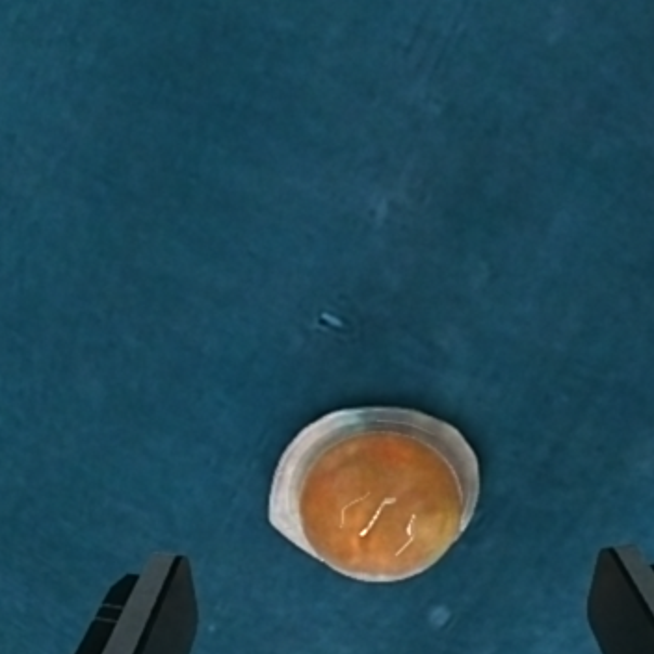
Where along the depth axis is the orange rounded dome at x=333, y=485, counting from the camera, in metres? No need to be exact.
0.24 m
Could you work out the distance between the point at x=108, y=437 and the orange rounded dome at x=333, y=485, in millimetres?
116 mm
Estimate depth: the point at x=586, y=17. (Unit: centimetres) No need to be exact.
21 cm
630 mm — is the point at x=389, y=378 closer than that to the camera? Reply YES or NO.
YES
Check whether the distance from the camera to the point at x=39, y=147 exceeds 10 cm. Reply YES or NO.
YES
